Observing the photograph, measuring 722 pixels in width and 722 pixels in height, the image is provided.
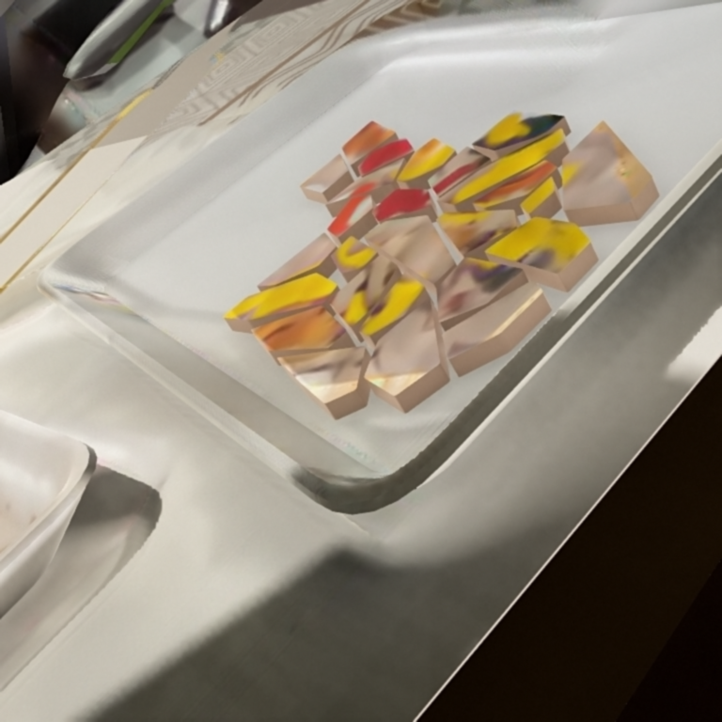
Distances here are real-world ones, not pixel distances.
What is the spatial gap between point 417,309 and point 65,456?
101 millimetres

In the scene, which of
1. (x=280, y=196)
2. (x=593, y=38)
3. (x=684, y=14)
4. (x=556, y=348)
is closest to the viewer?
(x=556, y=348)

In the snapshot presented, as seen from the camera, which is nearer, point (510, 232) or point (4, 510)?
point (510, 232)

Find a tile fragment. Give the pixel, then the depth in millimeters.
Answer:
(447, 177), 322 millimeters

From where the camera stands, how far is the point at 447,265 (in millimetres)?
273

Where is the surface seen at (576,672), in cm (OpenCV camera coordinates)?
(6.2, 8.9, 29.3)

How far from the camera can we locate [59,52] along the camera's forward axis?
1.49 metres

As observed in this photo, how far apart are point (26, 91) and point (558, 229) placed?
4.453ft

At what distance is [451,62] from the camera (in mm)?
439

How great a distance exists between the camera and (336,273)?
0.32 m

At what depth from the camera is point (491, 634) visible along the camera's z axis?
0.884 feet

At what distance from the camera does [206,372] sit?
296mm

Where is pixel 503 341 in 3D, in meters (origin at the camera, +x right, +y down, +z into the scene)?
(0.032, -0.004, 0.233)

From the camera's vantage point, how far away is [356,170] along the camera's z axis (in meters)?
0.38

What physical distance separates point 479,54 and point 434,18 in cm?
6.1

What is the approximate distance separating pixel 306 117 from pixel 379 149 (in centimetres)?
10.9

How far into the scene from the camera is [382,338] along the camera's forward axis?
258 millimetres

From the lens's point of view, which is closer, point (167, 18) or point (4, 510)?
point (4, 510)
